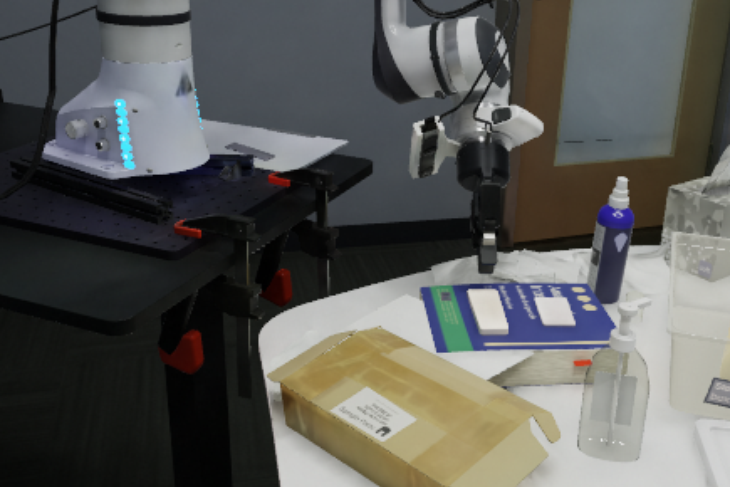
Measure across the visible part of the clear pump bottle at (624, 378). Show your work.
Actual size ≈ 6.3 cm
Endpoints: (586, 374), (649, 382)
Size in pixels = sqrt((649 - 586)^2 + (382 - 374)^2) = 64 px
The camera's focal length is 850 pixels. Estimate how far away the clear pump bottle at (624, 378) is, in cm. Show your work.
Depth = focal length * actual size / size in pixels = 850 * 6.3 / 64 = 83.7 cm
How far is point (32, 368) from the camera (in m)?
2.359
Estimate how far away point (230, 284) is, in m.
1.016
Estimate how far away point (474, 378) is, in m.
0.919
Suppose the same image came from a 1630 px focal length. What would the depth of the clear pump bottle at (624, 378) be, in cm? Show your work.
Depth = focal length * actual size / size in pixels = 1630 * 6.3 / 64 = 160.5 cm
